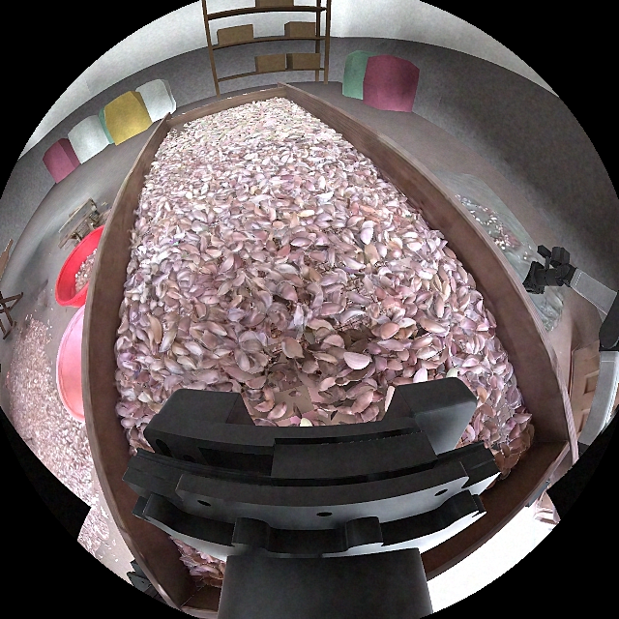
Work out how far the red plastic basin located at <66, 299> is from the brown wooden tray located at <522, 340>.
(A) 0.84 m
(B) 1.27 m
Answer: B
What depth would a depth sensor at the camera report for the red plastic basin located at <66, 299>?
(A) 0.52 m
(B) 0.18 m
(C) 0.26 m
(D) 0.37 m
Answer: A
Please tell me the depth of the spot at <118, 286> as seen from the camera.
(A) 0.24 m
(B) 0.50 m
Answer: A
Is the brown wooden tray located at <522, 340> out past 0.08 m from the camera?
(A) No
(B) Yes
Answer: B
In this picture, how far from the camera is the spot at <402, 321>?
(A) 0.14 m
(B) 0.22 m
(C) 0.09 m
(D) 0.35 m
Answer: B
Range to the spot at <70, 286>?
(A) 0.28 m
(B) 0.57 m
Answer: B
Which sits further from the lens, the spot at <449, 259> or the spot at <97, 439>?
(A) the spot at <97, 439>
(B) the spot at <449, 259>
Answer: B
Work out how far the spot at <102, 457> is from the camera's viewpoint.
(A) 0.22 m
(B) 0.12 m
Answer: B
